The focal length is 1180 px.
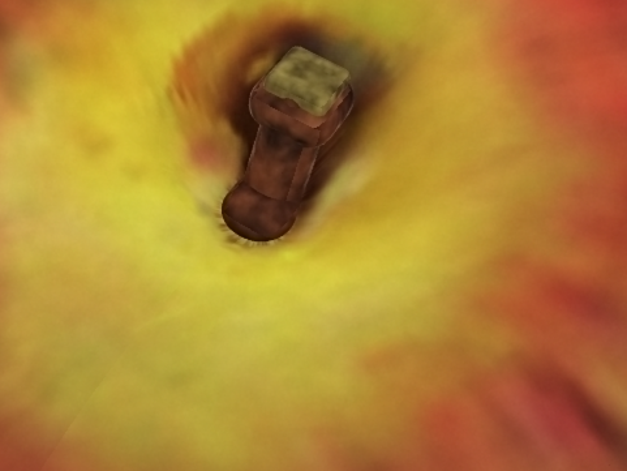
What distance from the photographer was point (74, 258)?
54 millimetres

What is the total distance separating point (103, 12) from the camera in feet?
0.196

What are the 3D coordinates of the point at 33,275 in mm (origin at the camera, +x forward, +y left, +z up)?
(53, 13, -2)

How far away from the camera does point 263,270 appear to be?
0.058 metres

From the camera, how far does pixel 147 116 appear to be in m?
0.060

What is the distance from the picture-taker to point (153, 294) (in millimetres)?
54

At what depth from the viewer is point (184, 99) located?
6.2 cm

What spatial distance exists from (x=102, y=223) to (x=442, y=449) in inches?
0.75

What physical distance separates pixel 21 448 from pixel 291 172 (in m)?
0.020

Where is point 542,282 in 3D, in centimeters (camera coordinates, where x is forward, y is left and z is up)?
(5.2, -1.0, -0.2)

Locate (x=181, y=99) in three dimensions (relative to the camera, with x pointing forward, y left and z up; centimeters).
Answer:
(6.2, 0.7, 0.7)

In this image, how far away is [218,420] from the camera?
5.0cm

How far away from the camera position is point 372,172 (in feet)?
0.200

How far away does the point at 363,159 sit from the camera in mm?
62

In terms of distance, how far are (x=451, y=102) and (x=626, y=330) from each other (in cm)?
1.5
